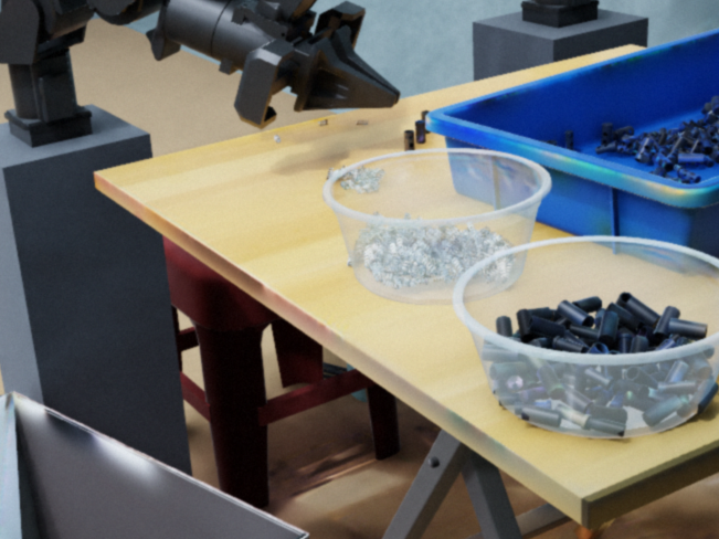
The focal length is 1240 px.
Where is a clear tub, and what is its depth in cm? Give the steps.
Location: (408, 241)
Edges: (340, 226), (533, 226)
Apparent span = 533 - 340 = 193 px
Actual span ~ 11.4 cm
Depth = focal length * actual span / apparent span = 1240 * 11.4 / 193 = 73.2 cm
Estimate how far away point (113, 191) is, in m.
1.001
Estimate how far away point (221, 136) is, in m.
2.798
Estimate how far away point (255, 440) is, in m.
1.402
